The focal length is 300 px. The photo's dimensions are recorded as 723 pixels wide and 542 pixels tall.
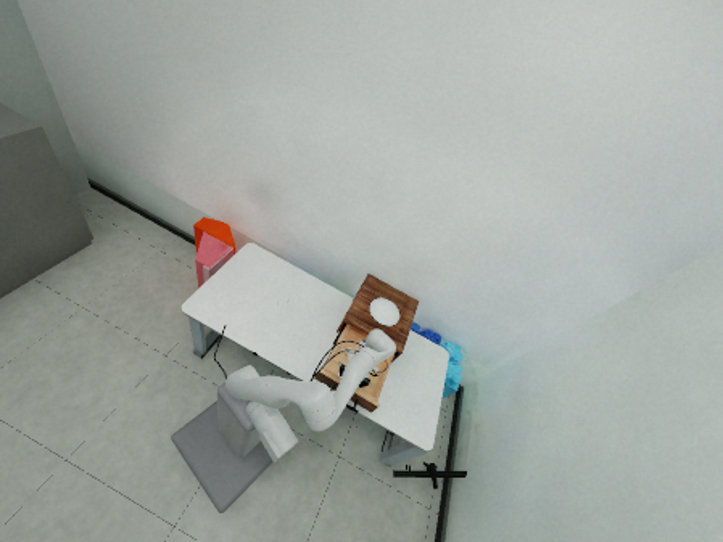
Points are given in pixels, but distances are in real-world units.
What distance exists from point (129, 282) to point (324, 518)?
1.85 metres

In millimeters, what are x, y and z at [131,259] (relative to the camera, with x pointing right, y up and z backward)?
(-1642, 75, -1989)

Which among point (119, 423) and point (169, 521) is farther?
point (119, 423)

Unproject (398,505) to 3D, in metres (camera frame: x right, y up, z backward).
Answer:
(0.183, -1.315, -1.686)

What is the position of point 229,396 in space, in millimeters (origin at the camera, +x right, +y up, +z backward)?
(-488, -453, -1042)

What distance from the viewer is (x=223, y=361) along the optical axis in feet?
5.93

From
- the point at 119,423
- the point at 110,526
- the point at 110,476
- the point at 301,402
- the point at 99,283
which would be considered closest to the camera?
the point at 301,402

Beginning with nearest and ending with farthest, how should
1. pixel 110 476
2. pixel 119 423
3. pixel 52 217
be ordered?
pixel 110 476 → pixel 119 423 → pixel 52 217

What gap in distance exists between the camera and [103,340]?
1634 mm

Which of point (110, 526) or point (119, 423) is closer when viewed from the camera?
point (110, 526)

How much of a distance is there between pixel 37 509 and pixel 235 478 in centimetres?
80.1

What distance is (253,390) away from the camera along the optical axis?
934 millimetres

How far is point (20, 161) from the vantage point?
1.35m

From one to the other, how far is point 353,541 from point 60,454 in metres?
1.47

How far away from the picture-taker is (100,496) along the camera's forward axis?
1.26 metres

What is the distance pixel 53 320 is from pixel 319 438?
168.3cm

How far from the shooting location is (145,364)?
1.64 meters

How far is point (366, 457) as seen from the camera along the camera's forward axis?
5.824 ft

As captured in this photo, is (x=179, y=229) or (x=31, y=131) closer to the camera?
(x=31, y=131)

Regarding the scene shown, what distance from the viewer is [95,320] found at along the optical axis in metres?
1.68

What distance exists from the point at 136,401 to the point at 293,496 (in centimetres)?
97.9

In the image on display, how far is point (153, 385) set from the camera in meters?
1.59

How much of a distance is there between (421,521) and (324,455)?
633mm
